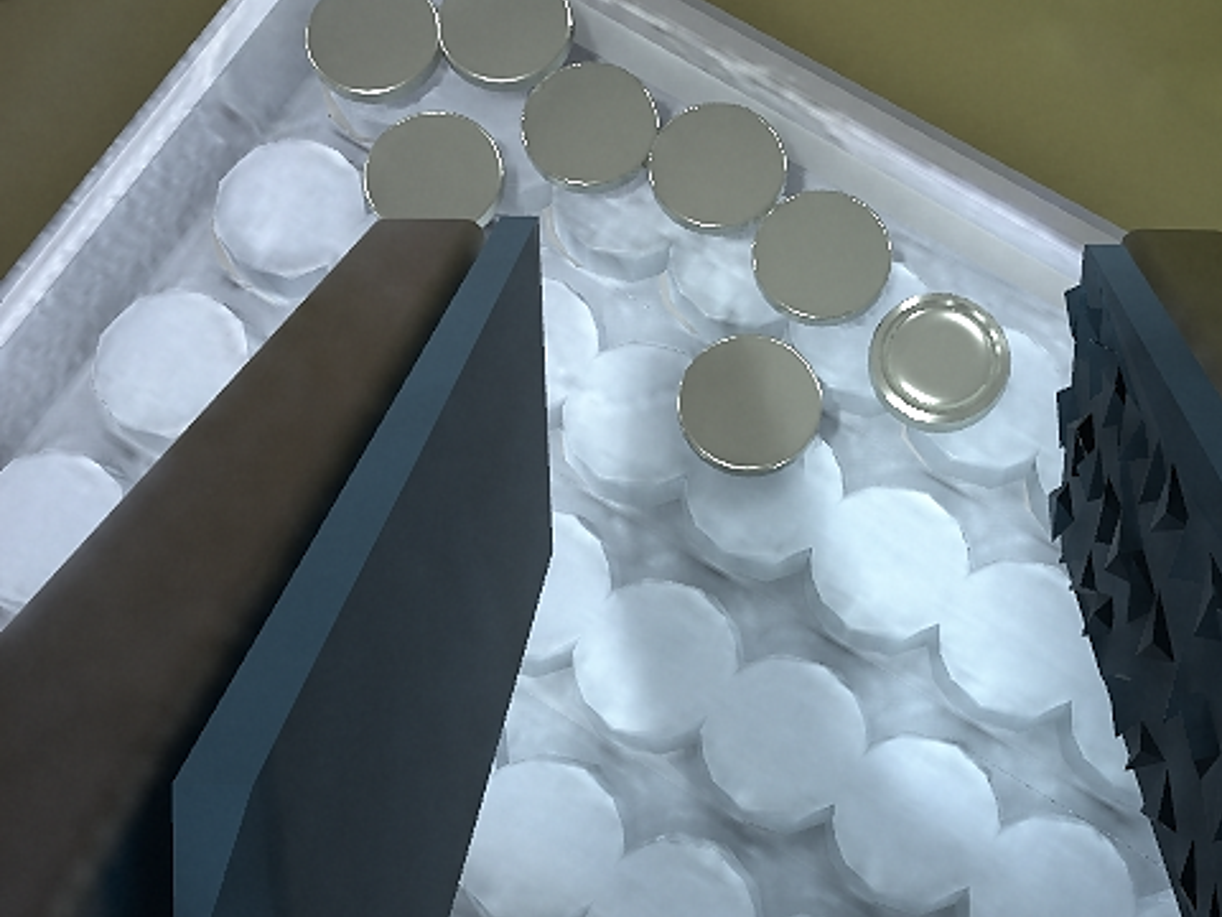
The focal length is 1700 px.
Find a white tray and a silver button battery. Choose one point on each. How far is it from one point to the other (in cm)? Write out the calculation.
White tray: pixel (933, 215), depth ≈ 14.2 cm
Silver button battery: pixel (762, 416), depth ≈ 13.3 cm
Gap across the image ≈ 2.2 cm
Depth gap = 14.2 - 13.3 = 0.9 cm
Total distance = sqrt(gap across the image^2 + depth gap^2) = sqrt(2.2^2 + 0.9^2) = 2.4 cm
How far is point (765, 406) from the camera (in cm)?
13.3
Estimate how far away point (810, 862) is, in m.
0.13
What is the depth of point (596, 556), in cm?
13.3
